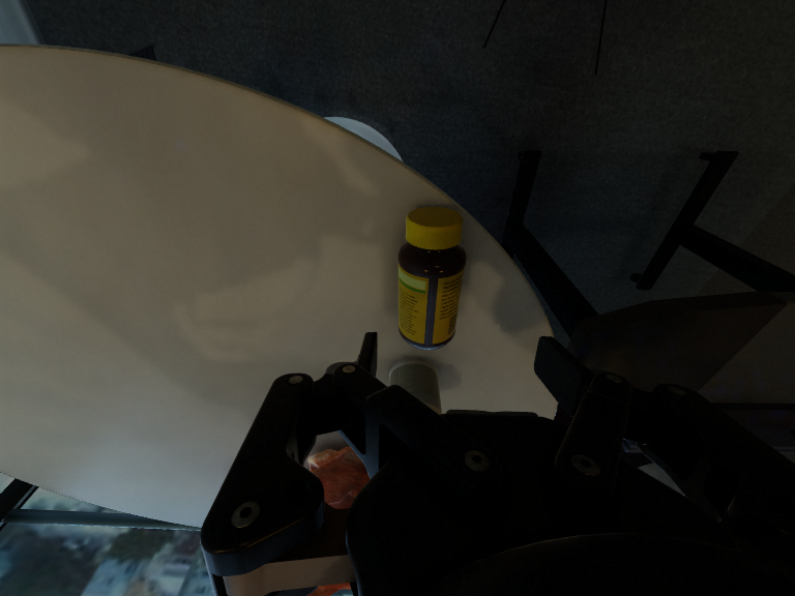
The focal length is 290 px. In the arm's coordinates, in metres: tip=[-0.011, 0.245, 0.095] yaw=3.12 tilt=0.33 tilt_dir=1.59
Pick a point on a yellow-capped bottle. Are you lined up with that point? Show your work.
Yellow-capped bottle: pixel (425, 317)
Where the gripper would land: (443, 292)
Error right in the picture ~ -0.011 m
Error up in the picture ~ -0.022 m
Picture right, in the arm's axes = (cos(yaw), sin(yaw)) = (cos(3.12), sin(3.12)) = (-1.000, 0.022)
Picture up, in the arm's axes = (-sin(yaw), cos(yaw)) = (-0.022, -1.000)
Move = error right * picture right + error up * picture up = -0.011 * (-1.000, 0.022) + (-0.022) * (-0.022, -1.000) = (0.011, 0.022) m
Target = tip + move = (-0.011, 0.245) + (0.011, 0.022) = (0.000, 0.267) m
Distance to move = sqrt(0.011**2 + 0.022**2) = 0.025 m
Lined up (within 0.02 m)? 0.025 >= 0.02, so no
